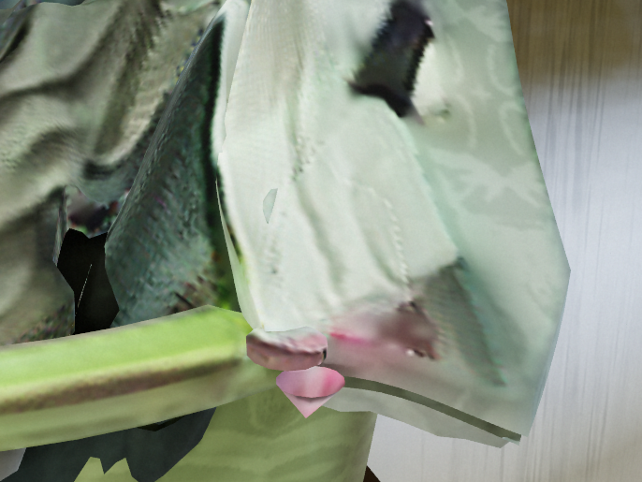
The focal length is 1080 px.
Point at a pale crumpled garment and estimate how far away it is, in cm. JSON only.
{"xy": [458, 317], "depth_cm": 31.4}
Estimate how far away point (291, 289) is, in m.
0.316
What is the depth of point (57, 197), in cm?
35.9
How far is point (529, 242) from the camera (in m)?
0.342
